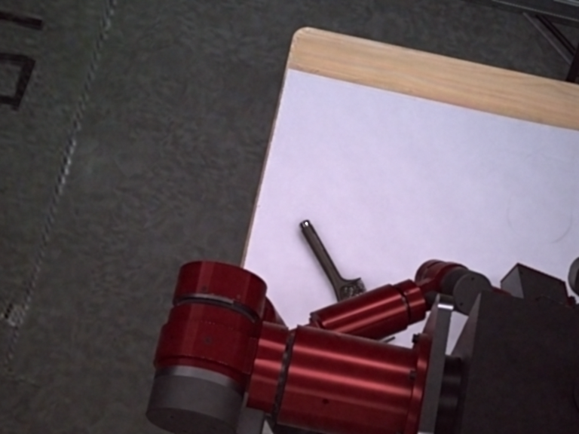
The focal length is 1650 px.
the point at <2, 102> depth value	3.19 m
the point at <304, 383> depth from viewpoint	1.70 m
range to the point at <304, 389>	1.71 m
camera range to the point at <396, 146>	2.50 m
